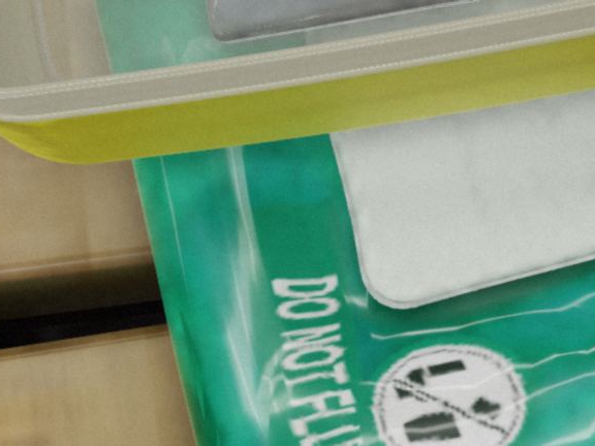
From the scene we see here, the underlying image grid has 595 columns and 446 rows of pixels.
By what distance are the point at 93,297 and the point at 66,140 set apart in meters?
0.097

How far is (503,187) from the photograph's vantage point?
0.421 meters

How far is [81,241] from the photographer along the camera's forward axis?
465 millimetres

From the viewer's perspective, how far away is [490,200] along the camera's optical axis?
0.420m

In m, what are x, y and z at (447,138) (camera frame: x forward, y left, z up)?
(0.424, -0.033, 0.018)

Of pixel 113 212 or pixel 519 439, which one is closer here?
pixel 519 439

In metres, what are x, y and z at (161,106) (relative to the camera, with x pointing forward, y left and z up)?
(0.376, 0.026, 0.023)

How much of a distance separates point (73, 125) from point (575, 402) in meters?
0.119

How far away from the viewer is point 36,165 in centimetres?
46.9

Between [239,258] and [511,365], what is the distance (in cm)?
6.3

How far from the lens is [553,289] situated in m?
0.418

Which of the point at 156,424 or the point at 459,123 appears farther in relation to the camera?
the point at 156,424

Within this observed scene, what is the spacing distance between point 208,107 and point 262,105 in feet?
0.036

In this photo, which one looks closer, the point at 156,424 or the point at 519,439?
the point at 519,439

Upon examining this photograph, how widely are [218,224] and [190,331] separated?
0.079ft

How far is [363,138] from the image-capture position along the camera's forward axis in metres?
0.426

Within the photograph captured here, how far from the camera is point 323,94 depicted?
38.1 cm

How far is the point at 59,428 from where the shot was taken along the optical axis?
1.486 ft

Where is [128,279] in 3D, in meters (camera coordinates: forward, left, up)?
(0.470, 0.041, -0.014)

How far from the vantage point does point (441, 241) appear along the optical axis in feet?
1.376

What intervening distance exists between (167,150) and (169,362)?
0.068m
